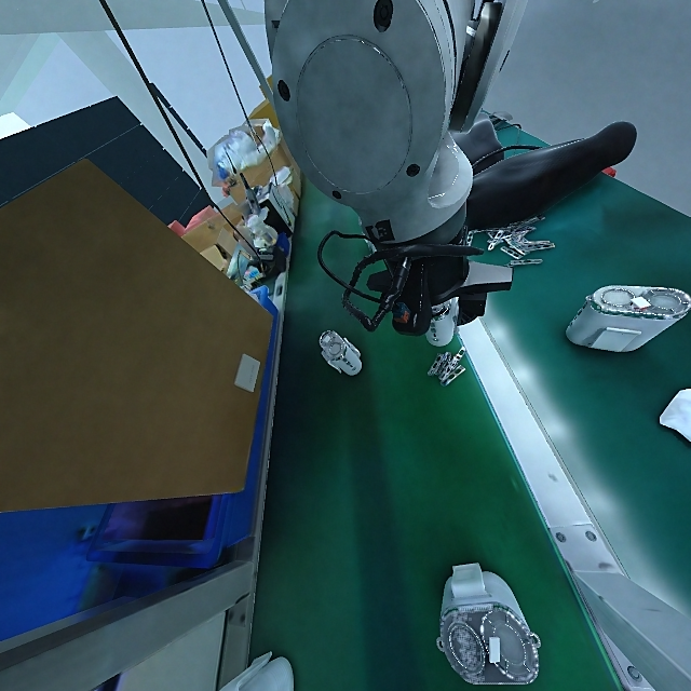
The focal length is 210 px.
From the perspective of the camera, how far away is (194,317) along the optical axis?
311 millimetres

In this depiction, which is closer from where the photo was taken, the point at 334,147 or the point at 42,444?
the point at 334,147

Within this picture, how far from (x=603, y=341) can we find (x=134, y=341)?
55.1 cm

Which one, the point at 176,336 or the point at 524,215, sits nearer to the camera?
the point at 176,336

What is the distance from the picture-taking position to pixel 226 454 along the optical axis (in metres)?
0.30

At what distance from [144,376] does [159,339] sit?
48 mm

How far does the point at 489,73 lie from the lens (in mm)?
85

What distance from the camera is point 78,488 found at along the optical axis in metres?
0.17

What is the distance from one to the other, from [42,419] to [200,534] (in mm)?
261

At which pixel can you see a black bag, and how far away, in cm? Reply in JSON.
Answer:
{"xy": [580, 163], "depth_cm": 35.6}

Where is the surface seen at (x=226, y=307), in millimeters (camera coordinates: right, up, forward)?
(-208, 67, 369)

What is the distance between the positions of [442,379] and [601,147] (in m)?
0.47

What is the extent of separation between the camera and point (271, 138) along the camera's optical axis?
874mm

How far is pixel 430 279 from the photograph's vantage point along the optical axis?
18.8cm

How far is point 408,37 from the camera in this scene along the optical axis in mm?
66

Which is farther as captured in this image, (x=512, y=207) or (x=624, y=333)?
(x=512, y=207)

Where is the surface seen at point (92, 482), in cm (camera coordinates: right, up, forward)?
(-21.9, -11.8, 18.3)

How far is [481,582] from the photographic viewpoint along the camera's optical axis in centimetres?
18.9
